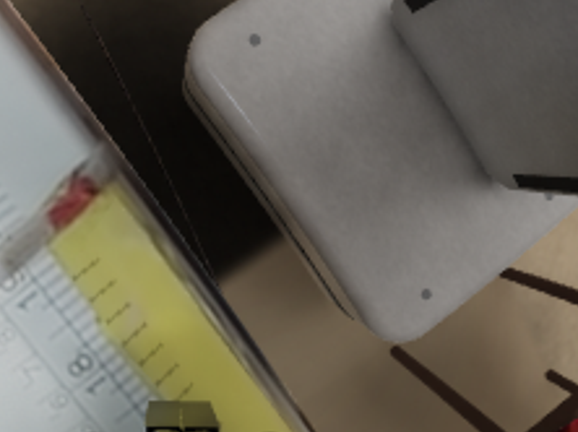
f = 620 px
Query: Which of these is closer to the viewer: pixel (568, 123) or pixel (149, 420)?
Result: Pixel (149, 420).
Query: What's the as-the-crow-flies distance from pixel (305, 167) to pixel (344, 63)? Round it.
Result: 11 centimetres.
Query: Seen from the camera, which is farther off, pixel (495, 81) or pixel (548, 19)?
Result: Pixel (495, 81).
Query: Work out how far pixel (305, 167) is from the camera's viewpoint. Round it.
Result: 61 centimetres.
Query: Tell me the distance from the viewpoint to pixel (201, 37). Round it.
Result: 58 centimetres.
